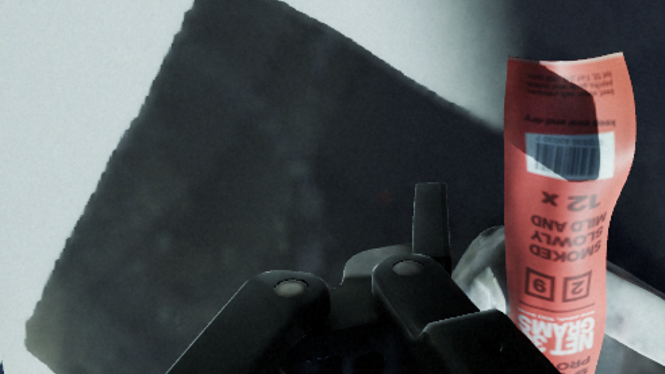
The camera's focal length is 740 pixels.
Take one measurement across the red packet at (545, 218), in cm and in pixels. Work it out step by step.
Actual span: about 2.8 cm
Edges: (504, 218), (610, 218)
Span in pixels = 610 - 504 = 106 px
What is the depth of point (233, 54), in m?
0.292
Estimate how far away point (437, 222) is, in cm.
14.1
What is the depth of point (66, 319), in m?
0.311
